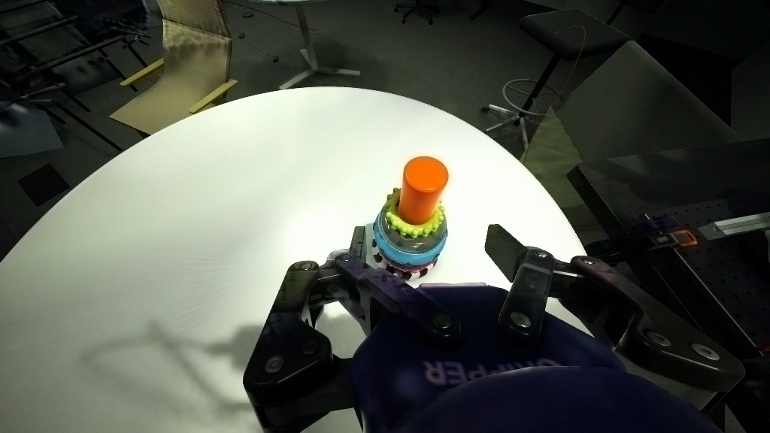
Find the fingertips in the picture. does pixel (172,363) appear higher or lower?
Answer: lower
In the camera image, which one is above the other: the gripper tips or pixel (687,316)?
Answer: the gripper tips
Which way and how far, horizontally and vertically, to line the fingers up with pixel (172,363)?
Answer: 12 inches to the left; 8 inches down
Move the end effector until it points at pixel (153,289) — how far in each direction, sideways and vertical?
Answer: 14 inches to the left; 6 inches down
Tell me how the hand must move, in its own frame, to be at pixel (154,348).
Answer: 13 inches to the left; 8 inches down; 2 inches forward
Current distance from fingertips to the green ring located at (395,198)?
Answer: 4 inches
